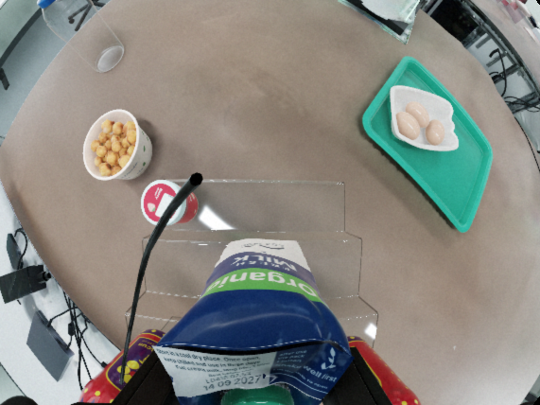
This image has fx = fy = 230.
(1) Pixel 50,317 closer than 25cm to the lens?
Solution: no
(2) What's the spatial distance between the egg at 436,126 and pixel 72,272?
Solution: 778mm
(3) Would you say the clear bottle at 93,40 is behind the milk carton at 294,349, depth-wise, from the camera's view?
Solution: yes
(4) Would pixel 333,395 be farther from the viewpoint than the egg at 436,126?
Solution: no
